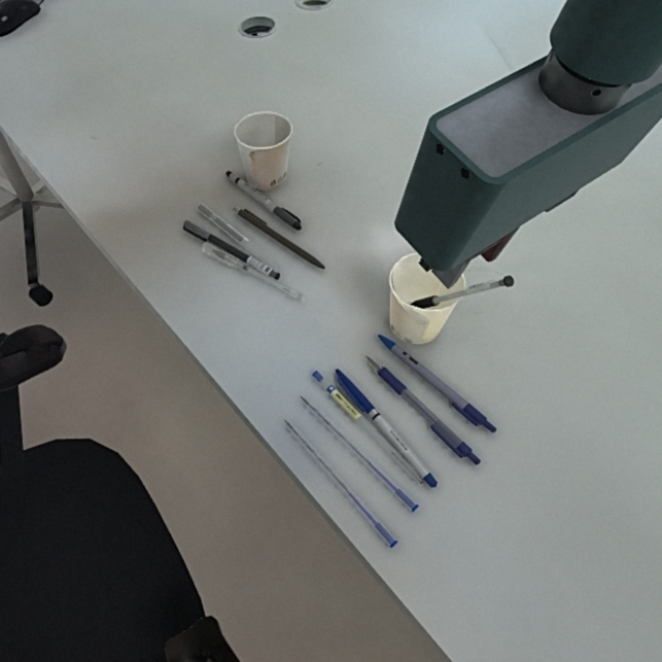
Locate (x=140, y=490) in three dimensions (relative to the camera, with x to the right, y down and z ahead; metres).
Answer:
(-0.273, 0.226, 0.776)

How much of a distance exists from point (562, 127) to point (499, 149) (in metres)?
0.034

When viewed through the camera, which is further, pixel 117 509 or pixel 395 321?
pixel 117 509

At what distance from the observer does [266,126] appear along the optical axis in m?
0.686

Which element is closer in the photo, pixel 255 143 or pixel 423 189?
pixel 423 189

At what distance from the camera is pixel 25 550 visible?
699 mm

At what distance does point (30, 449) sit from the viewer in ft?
2.631

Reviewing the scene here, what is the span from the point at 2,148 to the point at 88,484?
3.541ft

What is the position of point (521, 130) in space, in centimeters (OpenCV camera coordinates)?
(8.2, -8.9, 25.8)

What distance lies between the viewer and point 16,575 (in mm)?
683

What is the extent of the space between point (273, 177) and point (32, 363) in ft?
1.329

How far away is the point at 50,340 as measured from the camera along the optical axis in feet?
2.395

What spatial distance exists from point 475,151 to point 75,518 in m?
0.708

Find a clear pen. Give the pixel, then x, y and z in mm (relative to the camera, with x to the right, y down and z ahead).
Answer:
(392, 455), at (52, 109, 508)

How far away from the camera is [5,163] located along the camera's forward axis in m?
1.412

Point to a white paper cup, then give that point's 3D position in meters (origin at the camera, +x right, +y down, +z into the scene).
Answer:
(263,149), at (-0.080, -0.210, 0.639)

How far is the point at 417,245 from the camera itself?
0.307 m

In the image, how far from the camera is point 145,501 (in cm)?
76.7

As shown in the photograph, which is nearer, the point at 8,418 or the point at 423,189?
the point at 423,189
